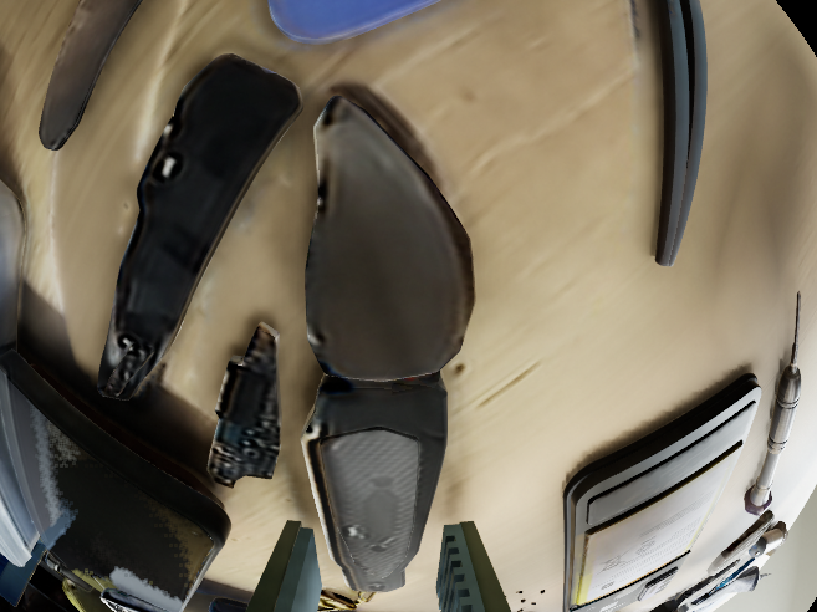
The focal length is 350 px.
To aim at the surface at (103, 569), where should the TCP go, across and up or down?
11.6 centimeters left and 4.5 centimeters down.

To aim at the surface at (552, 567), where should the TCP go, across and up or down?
6.4 centimeters right and 3.7 centimeters down.

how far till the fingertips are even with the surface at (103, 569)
Approx. 0.7 centimeters.

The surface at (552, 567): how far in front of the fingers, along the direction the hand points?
2.2 centimeters from the fingertips.

